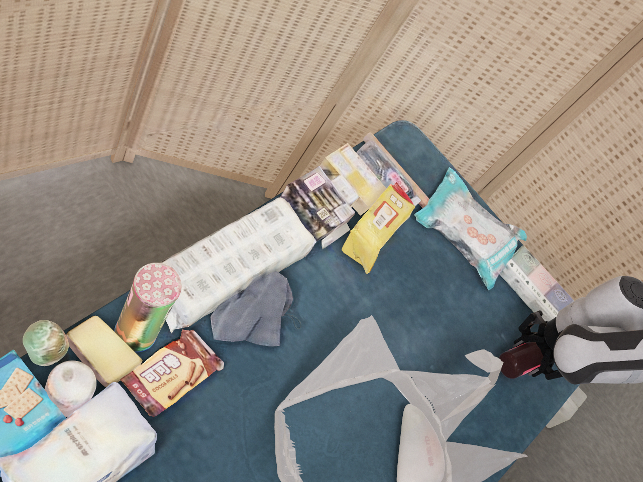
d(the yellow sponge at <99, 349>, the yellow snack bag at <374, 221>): 0.58 m
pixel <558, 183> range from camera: 2.10 m
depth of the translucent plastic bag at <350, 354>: 1.42 m
